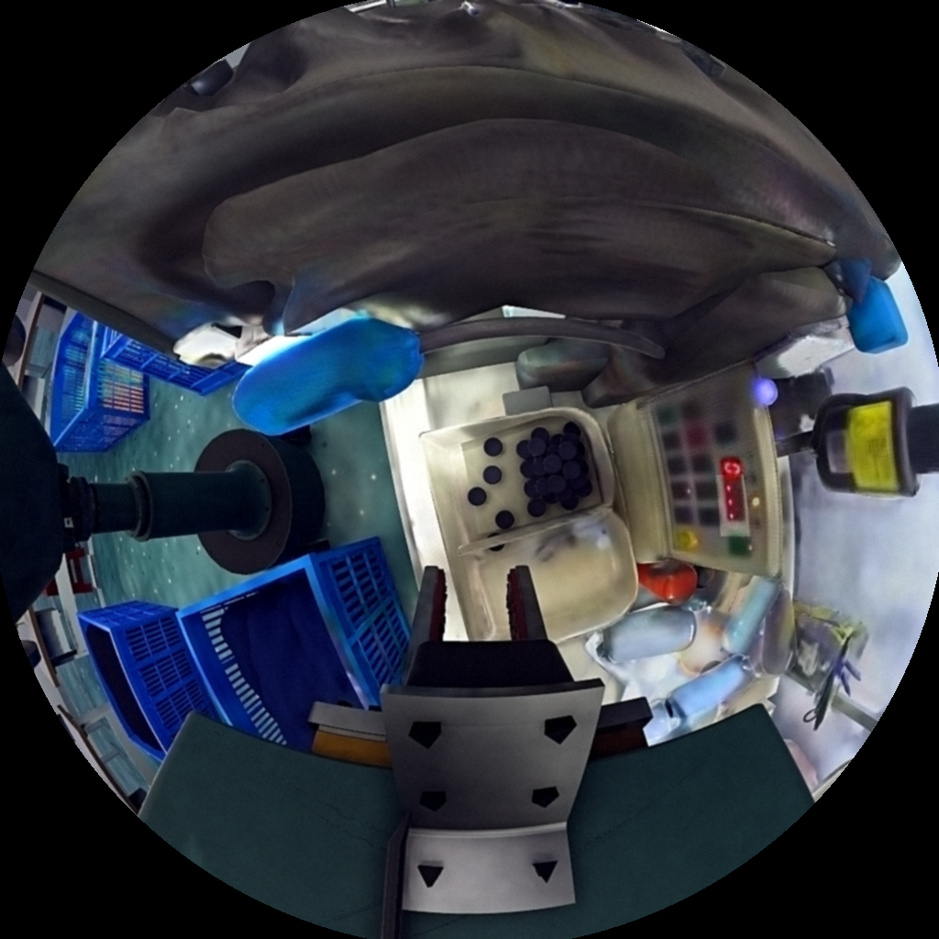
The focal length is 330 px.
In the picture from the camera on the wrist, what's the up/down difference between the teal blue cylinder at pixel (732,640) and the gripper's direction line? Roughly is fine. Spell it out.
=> Down nine inches
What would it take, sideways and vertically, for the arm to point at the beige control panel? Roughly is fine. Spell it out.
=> Right five inches / up two inches
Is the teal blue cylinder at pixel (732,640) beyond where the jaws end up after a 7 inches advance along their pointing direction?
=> No
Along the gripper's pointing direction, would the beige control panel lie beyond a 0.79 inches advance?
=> Yes
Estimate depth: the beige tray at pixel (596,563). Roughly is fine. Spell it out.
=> Ten inches
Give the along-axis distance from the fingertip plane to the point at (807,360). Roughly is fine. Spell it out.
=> Two inches
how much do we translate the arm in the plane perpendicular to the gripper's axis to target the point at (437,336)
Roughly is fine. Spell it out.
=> Left one inch / up four inches
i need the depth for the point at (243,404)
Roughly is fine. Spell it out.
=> Four inches
